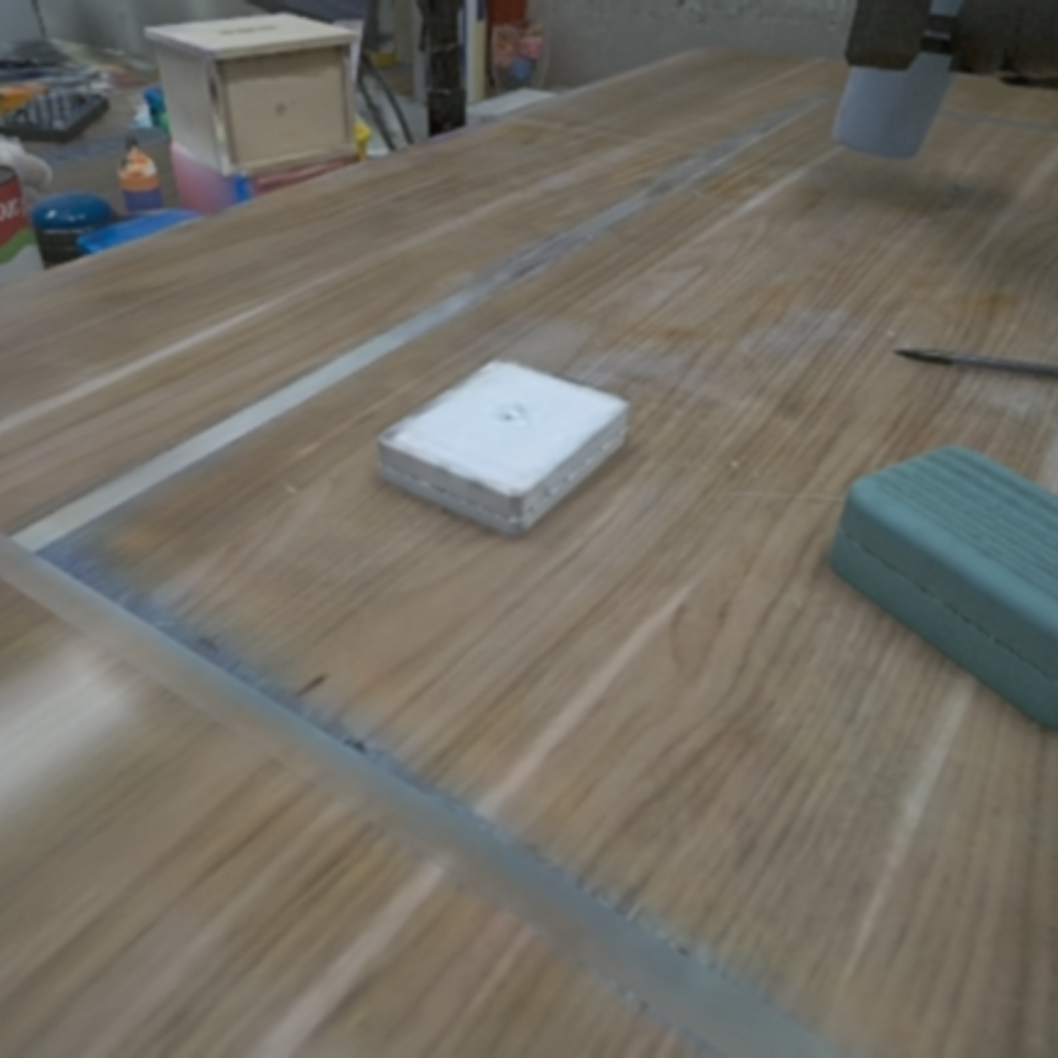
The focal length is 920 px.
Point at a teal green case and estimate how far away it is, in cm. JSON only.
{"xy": [914, 537], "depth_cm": 34.1}
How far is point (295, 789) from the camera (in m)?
0.299
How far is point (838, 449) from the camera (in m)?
0.461
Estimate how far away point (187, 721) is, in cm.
32.2
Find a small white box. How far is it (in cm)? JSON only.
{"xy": [525, 415], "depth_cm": 44.1}
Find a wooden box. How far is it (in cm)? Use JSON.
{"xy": [224, 77], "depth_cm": 82.7}
